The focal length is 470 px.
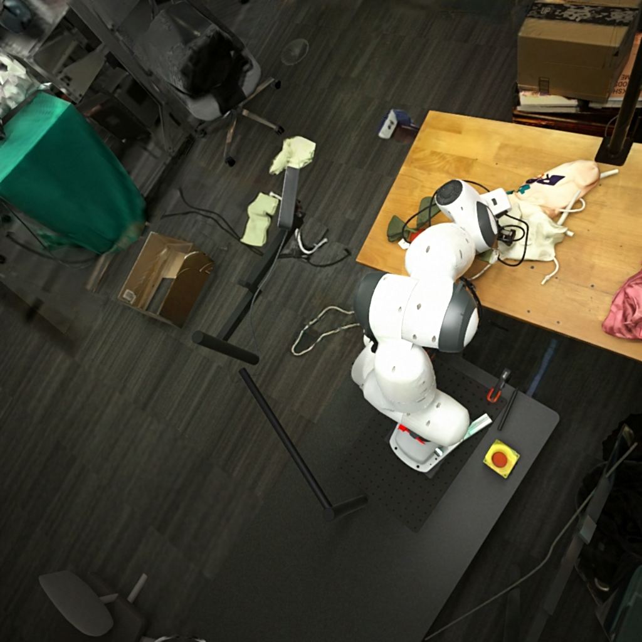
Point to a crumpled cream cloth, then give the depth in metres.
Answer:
[531, 199], 1.344 metres

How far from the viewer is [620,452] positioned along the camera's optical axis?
903mm

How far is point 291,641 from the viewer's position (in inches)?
54.89

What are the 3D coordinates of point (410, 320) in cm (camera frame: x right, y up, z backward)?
(14.8, 0.1, -77.6)

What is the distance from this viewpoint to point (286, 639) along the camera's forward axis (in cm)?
140.1

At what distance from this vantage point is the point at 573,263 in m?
1.297

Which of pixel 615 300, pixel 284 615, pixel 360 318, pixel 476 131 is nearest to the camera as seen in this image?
pixel 360 318

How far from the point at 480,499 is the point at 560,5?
1663 mm

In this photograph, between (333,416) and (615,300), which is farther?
(333,416)

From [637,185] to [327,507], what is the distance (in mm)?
1204

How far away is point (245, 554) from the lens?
60.22 inches

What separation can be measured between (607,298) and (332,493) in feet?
3.180

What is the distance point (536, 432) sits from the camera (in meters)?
1.309

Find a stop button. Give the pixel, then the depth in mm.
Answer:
[505, 463], 1226 mm

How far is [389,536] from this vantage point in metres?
1.377

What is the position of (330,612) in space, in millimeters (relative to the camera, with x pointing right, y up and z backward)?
(27, -856, -1376)

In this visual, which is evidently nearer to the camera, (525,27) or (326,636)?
(326,636)

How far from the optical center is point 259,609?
1458 millimetres

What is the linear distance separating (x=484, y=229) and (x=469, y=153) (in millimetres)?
576
